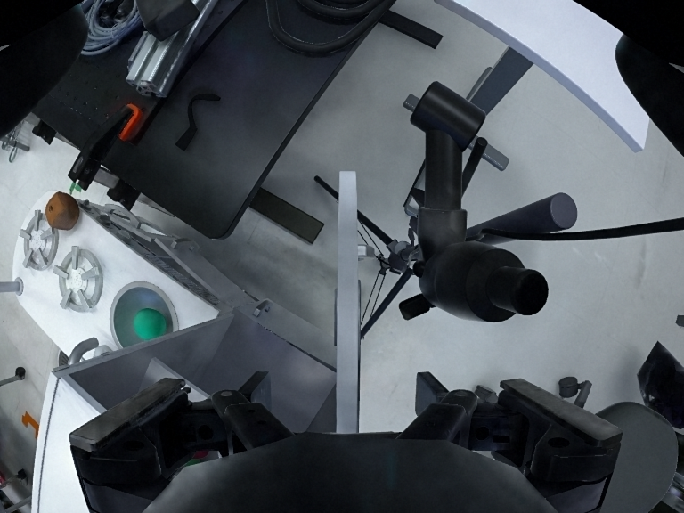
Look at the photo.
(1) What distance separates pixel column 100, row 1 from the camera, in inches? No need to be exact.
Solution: 12 in
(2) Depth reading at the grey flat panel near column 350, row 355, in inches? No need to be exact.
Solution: 5 in
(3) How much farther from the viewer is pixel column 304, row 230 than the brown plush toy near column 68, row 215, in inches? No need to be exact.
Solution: 18 in
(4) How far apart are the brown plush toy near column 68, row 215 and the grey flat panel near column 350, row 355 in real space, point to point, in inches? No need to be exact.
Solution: 27 in
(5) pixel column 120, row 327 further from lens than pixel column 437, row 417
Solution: yes
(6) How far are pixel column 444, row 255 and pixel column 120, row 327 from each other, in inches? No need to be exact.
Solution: 26 in
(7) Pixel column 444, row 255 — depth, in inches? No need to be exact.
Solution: 7 in
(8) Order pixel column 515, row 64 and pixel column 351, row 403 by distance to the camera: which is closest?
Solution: pixel column 351, row 403
